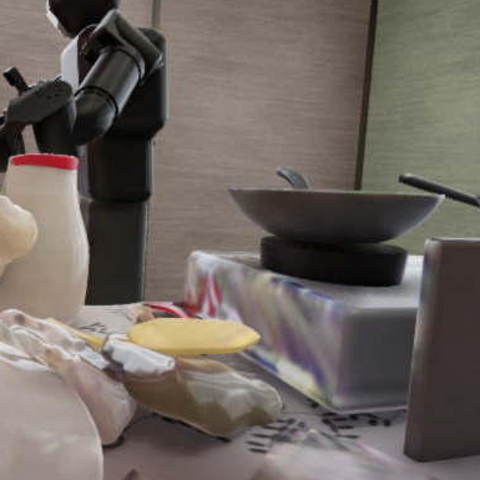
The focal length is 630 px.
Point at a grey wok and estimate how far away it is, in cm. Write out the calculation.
Pixel: (343, 208)
Endpoints: (229, 192), (418, 226)
Apparent span = sqrt((418 - 229)**2 + (226 - 192)**2) = 192 px
Real span ~ 21.7 cm
Distance from the camera = focal length * real span / apparent span = 630 * 21.7 / 192 = 71.2 cm
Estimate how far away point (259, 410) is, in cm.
55.5
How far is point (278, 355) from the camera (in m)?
0.672
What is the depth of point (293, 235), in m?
0.723
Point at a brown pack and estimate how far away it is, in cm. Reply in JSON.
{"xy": [200, 377], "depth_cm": 51.2}
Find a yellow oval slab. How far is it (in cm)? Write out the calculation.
Pixel: (225, 342)
Endpoints: (127, 336), (260, 336)
Apparent span = 260 - 127 = 133 px
Real span ~ 13.3 cm
Distance from the camera = focal length * real span / apparent span = 630 * 13.3 / 133 = 63.0 cm
